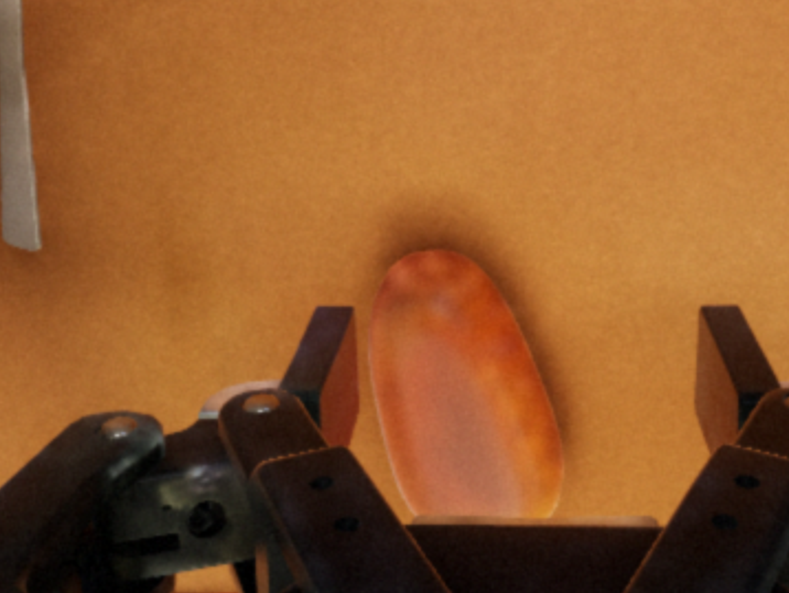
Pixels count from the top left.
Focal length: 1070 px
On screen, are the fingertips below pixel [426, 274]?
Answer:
yes
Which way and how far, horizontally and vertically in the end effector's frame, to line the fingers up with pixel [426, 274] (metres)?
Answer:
left by 0.025 / down by 0.010
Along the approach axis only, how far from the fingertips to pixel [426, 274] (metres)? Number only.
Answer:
0.066
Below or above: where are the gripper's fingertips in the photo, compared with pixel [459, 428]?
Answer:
above
